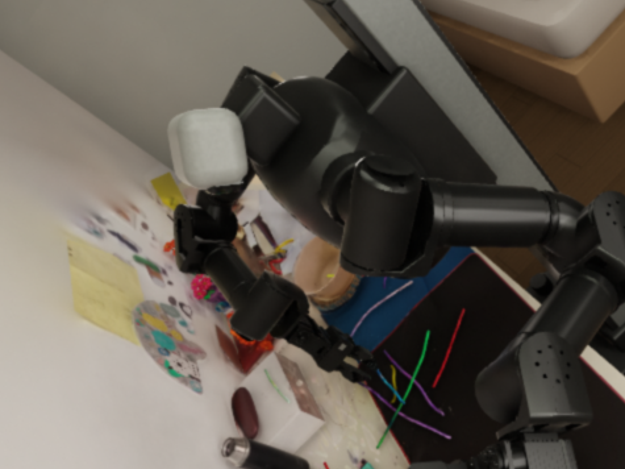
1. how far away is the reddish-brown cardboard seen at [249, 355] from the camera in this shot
approximately 1.71 meters
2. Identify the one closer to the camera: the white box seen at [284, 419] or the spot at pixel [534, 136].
the white box seen at [284, 419]
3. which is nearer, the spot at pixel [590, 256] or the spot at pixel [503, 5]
the spot at pixel [590, 256]
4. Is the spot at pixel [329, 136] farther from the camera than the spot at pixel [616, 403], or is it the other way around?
the spot at pixel [616, 403]
